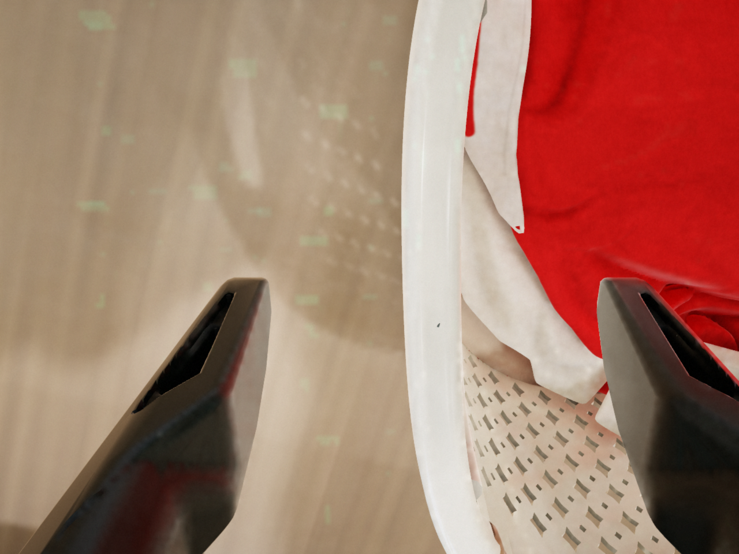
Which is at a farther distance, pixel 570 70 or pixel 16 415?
pixel 16 415

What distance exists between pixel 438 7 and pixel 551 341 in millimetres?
155

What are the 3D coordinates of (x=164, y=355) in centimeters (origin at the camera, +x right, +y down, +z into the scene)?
(-7.9, 3.0, 29.9)

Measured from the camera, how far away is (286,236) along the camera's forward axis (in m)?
0.28

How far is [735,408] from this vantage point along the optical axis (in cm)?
6.9

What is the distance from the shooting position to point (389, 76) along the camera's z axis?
268 mm

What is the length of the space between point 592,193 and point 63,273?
0.19m

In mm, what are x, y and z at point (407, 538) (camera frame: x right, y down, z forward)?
(17, 115, 338)

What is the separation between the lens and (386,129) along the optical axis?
0.900 feet

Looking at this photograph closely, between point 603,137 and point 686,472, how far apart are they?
155mm

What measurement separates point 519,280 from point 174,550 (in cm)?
18.8

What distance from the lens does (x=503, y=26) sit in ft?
0.67

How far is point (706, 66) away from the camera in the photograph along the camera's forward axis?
203 mm

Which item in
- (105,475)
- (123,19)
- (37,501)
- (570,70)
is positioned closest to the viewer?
(105,475)

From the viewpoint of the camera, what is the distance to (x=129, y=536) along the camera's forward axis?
0.200ft

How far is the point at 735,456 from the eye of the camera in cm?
6.7

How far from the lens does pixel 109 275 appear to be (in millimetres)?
286

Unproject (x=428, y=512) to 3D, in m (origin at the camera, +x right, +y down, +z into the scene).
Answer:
(0.026, 0.102, 0.334)

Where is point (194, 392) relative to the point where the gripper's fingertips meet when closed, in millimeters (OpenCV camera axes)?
(-25, 9, -23)

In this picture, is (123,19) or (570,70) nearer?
(570,70)

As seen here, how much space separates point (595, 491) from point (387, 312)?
0.10 m

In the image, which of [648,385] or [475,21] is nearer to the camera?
[648,385]

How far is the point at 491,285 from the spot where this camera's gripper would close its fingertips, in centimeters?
15.8

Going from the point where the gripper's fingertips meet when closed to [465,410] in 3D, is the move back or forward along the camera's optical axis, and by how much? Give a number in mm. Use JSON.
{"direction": "forward", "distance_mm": 81}

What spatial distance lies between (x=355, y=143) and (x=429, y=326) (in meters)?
0.15

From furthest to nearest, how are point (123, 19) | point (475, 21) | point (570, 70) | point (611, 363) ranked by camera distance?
point (123, 19), point (570, 70), point (475, 21), point (611, 363)

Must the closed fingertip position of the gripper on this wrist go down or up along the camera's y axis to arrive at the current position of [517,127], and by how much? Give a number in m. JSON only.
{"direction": "up", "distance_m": 0.043}
